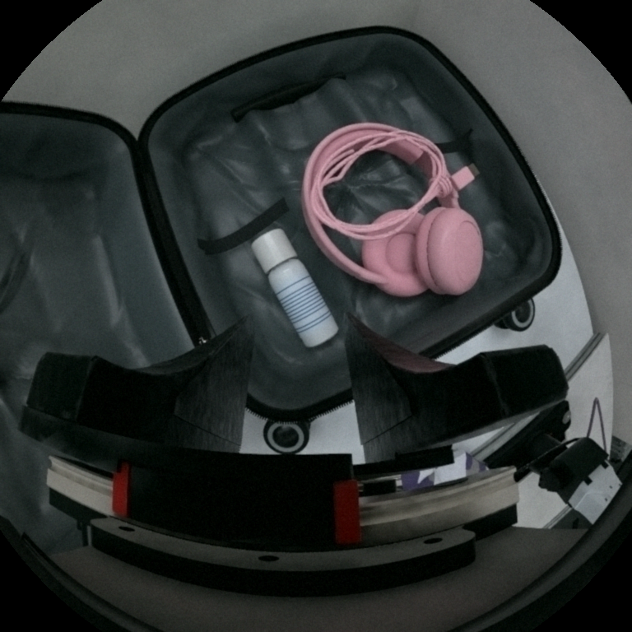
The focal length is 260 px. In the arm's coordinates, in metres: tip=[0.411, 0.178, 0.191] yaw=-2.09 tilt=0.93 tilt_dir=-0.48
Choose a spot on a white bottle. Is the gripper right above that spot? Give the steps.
White bottle: pixel (296, 281)
Where the gripper would land: (308, 305)
Offset right in the image ~ -0.011 m
Offset up in the image ~ 0.025 m
Image right, in the arm's axes = (cos(yaw), sin(yaw)) = (cos(-2.09), sin(-2.09)) = (-0.496, -0.868)
Image up, in the arm's axes = (-sin(yaw), cos(yaw)) = (0.868, -0.496)
Move = offset right * image right + offset up * image up = -0.011 * (-0.496, -0.868) + 0.025 * (0.868, -0.496) = (0.027, -0.003) m
New position = tip + move = (0.411, 0.178) + (0.027, -0.003) = (0.438, 0.175) m
Distance to move = sqrt(0.027**2 + (-0.003)**2) = 0.027 m
Lined up (within 0.02 m)? 0.027 >= 0.02, so no
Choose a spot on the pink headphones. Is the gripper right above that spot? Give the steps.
Pink headphones: pixel (400, 245)
Where the gripper would land: (308, 305)
Offset right in the image ~ 0.096 m
Offset up in the image ~ 0.060 m
Image right, in the arm's axes = (cos(yaw), sin(yaw)) = (cos(-2.09), sin(-2.09)) = (-0.496, -0.868)
Image up, in the arm's axes = (-sin(yaw), cos(yaw)) = (0.868, -0.496)
Move = offset right * image right + offset up * image up = 0.096 * (-0.496, -0.868) + 0.060 * (0.868, -0.496) = (0.004, -0.113) m
New position = tip + move = (0.411, 0.178) + (0.004, -0.113) = (0.415, 0.065) m
Distance to move = sqrt(0.004**2 + (-0.113)**2) = 0.113 m
Lined up (within 0.02 m)? 0.113 >= 0.02, so no
